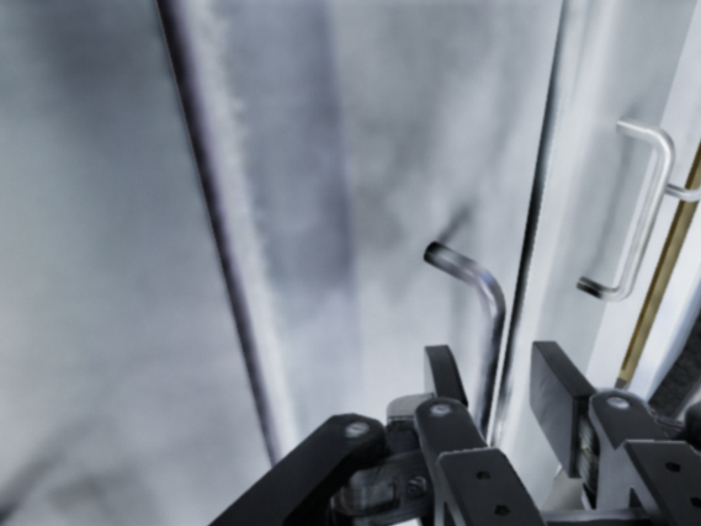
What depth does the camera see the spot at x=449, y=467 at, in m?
Approximately 0.093 m.
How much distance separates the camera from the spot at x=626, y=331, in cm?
Depth: 54.3 cm.
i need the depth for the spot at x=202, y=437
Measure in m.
Looks like 0.165 m.
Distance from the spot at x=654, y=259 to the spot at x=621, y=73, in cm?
My estimate is 30.8 cm.
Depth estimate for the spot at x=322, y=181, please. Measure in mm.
Approximately 143 mm.
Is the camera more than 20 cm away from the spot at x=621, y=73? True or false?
true
